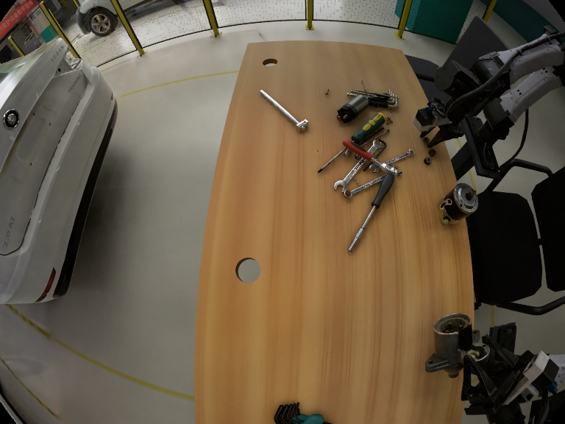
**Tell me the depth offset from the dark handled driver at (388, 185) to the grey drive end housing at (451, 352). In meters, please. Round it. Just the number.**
-0.20

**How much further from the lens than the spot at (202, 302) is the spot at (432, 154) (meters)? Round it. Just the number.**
0.07

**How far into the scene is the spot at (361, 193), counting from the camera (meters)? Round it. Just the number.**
0.48

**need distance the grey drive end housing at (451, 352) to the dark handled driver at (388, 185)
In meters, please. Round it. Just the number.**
0.35

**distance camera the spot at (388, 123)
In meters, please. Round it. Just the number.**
0.54

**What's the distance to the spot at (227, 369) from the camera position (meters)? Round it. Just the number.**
0.37

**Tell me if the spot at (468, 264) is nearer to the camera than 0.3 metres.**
no

